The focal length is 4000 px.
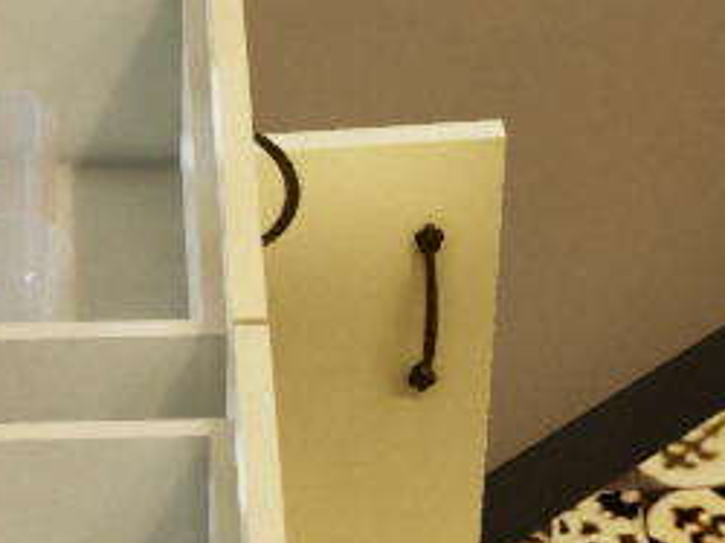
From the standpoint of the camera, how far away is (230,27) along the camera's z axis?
2170mm

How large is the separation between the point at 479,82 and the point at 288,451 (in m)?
0.460

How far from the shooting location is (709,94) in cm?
317.3

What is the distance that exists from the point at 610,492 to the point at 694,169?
30.2 cm

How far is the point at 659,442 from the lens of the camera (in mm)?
3379

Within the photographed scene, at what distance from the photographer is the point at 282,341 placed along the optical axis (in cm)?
252.2

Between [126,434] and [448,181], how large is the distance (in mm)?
547

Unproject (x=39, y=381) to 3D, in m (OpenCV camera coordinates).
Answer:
(-0.164, 0.056, 2.032)

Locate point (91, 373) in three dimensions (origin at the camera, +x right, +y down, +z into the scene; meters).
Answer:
(-0.137, 0.051, 2.031)

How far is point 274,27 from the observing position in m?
2.734

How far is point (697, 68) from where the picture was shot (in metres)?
3.142

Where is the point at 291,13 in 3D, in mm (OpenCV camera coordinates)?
(-49, -177, 2739)

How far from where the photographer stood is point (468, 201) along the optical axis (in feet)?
8.116

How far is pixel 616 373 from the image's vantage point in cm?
327.9

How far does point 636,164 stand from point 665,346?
0.226 meters

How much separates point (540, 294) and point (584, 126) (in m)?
0.151

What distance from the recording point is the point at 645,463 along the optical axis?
132.86 inches

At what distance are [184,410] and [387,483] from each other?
22.59 inches
